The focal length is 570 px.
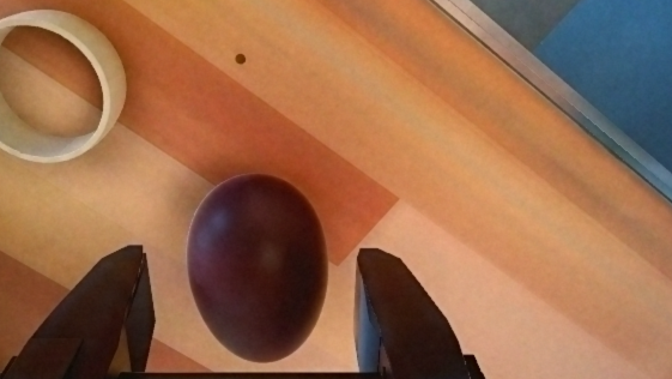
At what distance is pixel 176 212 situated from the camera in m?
0.17

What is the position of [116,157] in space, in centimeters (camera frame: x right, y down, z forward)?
(-6.5, -0.9, 16.4)

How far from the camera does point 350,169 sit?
17.1cm

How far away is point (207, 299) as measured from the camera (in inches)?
5.70

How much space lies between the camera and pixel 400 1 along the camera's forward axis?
151 millimetres

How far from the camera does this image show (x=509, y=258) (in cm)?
18.8

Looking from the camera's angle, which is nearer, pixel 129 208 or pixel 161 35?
pixel 161 35

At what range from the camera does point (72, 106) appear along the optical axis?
0.514ft

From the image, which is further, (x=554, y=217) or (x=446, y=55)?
(x=554, y=217)

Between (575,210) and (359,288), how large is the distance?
8.2 centimetres

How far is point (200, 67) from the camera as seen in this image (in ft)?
0.51

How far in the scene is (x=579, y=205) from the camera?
0.595ft

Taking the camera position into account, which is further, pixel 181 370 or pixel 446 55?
pixel 181 370

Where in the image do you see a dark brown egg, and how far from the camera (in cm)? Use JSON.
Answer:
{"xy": [285, 253], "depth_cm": 14.0}

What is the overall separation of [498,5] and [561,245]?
0.56 meters

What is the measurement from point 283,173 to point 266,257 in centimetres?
3.8

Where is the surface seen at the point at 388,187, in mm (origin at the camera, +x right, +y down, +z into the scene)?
(16, -1, 174)

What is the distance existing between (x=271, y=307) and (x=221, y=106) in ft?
0.19
